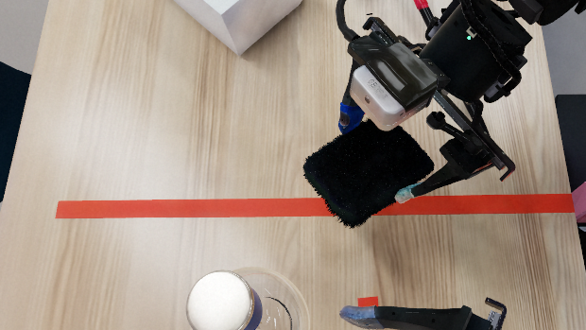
<question>Taking depth into account, what's the distance between the stopper at x=215, y=308 and point x=309, y=194? (Unit: millimeters) Number only.</question>
<answer>213</answer>
<question>If you measured from the camera, how much farther would point x=330, y=78 be than the stopper at x=215, y=308? (Unit: millimeters) Number only.</question>
<answer>239</answer>
<question>What's the depth of point x=371, y=162 in this frame? (Unit: millimeters) Number only.</question>
<answer>449</answer>
<question>If I'm looking through this camera, how far away is point x=368, y=192? (Unit: millimeters) Number only.</question>
<answer>440</answer>
